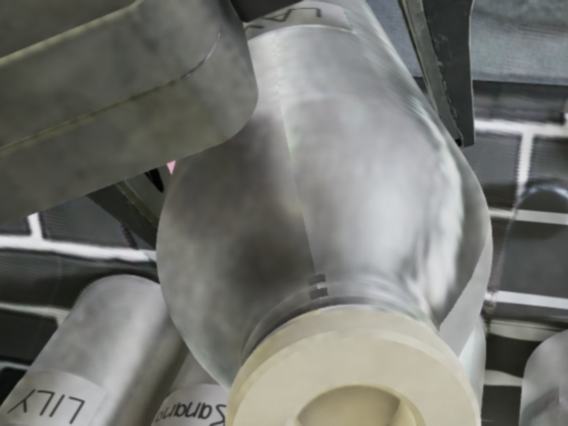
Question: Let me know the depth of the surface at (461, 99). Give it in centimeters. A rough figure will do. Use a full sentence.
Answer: In this image, the depth of the surface at (461, 99) is roughly 18 centimeters.

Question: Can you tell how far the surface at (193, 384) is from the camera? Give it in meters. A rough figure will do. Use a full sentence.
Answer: From the viewpoint of this photo, the surface at (193, 384) is 0.35 meters away.

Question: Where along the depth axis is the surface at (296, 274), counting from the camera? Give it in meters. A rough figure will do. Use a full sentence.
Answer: The distance from the camera to the surface at (296, 274) is 0.13 meters.

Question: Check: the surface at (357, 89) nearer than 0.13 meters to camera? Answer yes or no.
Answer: no

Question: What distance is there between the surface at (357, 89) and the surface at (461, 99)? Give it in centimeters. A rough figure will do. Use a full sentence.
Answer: The segment joining the surface at (357, 89) and the surface at (461, 99) has a length of 3 centimeters.

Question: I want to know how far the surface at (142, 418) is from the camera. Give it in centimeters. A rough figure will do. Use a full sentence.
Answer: The surface at (142, 418) lies at roughly 37 centimeters from the camera.

